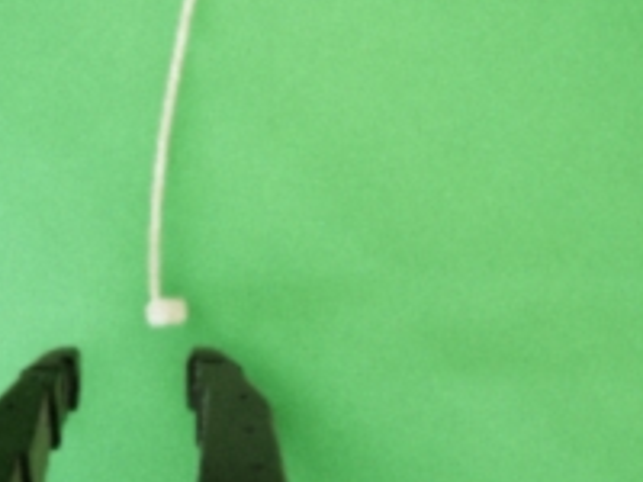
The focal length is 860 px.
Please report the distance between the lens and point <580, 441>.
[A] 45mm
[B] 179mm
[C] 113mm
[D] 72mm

B

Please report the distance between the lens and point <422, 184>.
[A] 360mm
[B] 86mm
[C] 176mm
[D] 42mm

C

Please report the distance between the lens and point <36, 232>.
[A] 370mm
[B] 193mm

B

